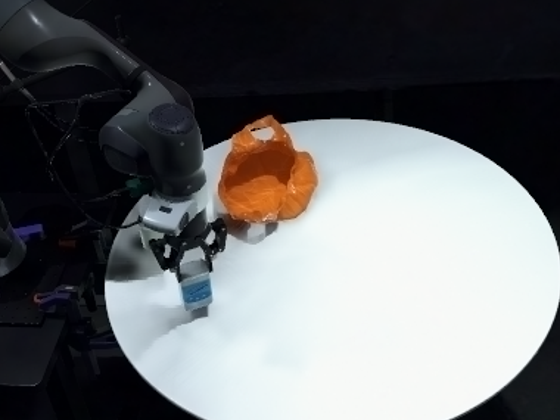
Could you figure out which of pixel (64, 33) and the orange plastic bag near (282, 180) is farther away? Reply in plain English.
The orange plastic bag near (282, 180) is the more distant one.

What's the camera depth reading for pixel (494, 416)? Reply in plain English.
It's about 8.7ft away.

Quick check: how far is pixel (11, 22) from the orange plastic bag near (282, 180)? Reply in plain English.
Around 2.5ft.

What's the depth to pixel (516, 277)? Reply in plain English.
The camera is 5.5ft from pixel (516, 277).

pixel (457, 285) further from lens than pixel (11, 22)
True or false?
True.

